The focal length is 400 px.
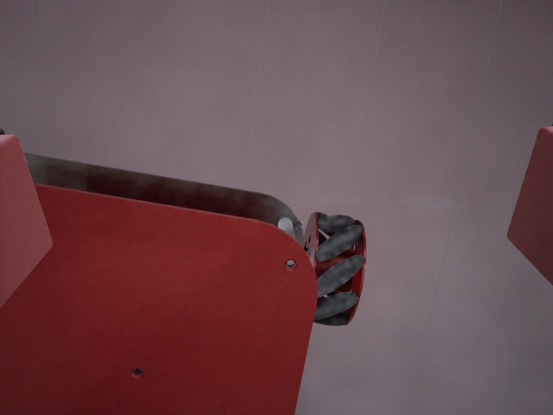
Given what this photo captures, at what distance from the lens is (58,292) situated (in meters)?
0.404

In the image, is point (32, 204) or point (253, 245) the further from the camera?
point (253, 245)

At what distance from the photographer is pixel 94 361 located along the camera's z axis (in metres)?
0.419

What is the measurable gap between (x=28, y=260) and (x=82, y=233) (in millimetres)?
352

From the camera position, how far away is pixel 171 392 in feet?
1.400

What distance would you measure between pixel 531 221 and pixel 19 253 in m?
0.092

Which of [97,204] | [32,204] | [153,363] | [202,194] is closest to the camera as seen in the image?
[32,204]

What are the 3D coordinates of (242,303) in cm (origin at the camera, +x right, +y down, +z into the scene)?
(-3.4, 9.8, 40.9)

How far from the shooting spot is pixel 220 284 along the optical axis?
1.328 feet

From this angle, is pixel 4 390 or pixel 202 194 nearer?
pixel 4 390

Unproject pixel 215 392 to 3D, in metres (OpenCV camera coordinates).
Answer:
(-0.065, 0.196, 0.427)

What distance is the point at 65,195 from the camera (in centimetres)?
38.6

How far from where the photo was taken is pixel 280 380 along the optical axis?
425 millimetres

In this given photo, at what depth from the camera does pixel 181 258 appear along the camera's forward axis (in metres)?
0.399

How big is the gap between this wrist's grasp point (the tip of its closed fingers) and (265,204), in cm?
49.8

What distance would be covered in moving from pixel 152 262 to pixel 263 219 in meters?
0.210

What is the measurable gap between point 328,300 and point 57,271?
0.352 meters

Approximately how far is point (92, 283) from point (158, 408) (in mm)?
153

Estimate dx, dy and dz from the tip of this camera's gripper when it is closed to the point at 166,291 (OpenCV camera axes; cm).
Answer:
(-11.1, 8.8, 32.9)

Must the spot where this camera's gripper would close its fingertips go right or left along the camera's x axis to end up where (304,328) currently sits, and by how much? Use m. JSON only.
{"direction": "right", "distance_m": 0.028}

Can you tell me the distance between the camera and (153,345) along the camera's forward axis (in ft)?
1.366

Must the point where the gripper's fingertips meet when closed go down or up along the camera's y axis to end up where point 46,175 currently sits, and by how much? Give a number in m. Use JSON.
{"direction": "up", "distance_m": 0.041}

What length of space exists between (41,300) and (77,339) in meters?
0.054

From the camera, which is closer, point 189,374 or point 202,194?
point 189,374

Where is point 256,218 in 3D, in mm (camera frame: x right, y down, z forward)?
(-28, 16, 577)

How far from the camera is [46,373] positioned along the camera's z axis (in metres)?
0.421

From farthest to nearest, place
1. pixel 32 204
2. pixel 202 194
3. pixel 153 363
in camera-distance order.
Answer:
pixel 202 194 > pixel 153 363 > pixel 32 204
